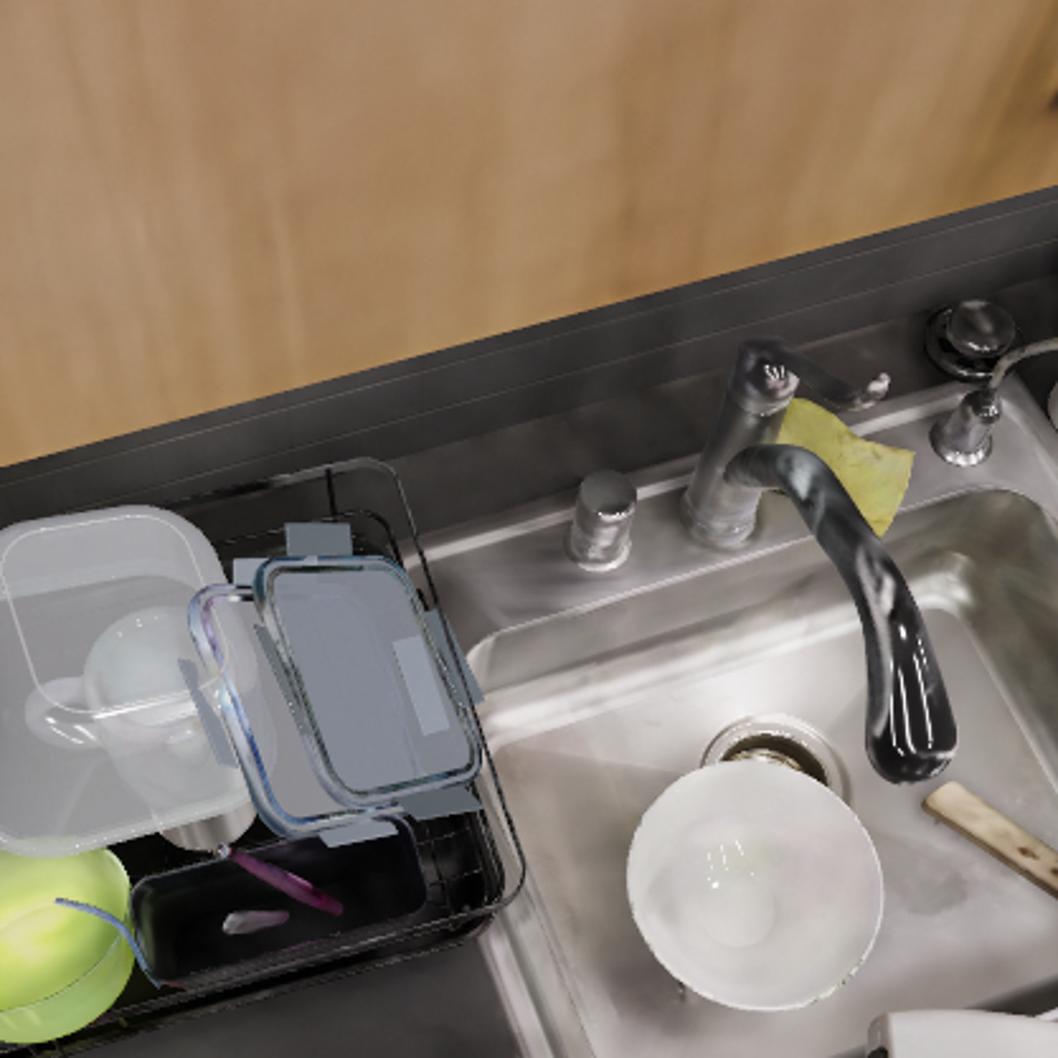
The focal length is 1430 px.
Query: depth of the white bowl
[inches]
Result: roughly 41.0 inches
Query: is the white bowl thinner than 20 inches across
(yes/no)
Result: yes
Query: Along the viewing direction, how far away is the clear plastic container near 62,683? [inches]
Result: roughly 27.3 inches
Query: Compute the norm of the vector from the clear plastic container near 62,683 to the white bowl near 787,881. [inches]
Result: roughly 22.6 inches
